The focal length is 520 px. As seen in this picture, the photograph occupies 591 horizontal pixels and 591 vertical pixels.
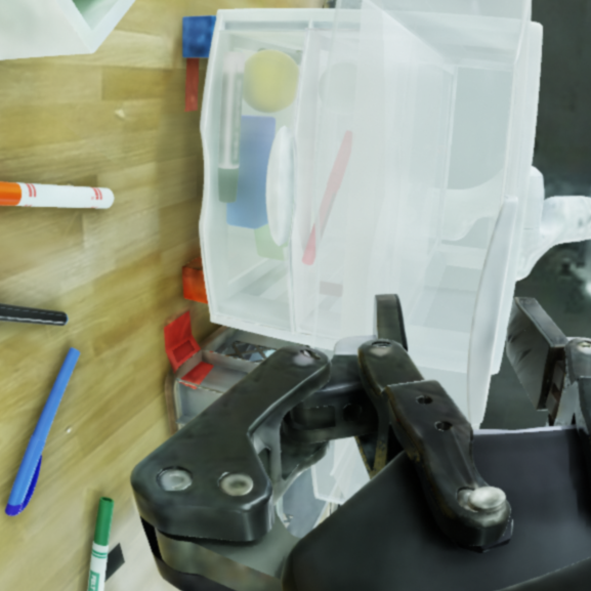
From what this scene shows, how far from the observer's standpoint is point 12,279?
1.027 feet

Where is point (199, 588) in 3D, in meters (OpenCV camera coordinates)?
(-0.019, 0.054, 0.086)

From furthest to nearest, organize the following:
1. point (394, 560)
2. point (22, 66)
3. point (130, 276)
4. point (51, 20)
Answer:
point (130, 276), point (22, 66), point (51, 20), point (394, 560)

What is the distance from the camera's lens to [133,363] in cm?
45.8

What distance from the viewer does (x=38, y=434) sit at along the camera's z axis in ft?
1.13

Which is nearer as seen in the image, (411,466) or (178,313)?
(411,466)

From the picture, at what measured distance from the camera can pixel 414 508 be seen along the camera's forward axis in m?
0.08

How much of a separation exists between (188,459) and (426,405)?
0.04 metres

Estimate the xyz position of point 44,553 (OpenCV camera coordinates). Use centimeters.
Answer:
(-20.9, 21.9, 36.5)

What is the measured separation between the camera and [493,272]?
160 millimetres

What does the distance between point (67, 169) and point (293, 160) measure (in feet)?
0.55

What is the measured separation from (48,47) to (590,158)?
132.8cm

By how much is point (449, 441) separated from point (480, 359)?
0.10 m

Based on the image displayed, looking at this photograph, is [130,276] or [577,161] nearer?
[130,276]

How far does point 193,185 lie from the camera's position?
49.6cm

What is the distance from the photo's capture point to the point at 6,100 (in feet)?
0.90

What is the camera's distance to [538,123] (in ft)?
3.92

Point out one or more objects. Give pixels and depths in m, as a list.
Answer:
- white marker (77, 195): 0.336 m
- white pen holder (78, 2): 0.237 m
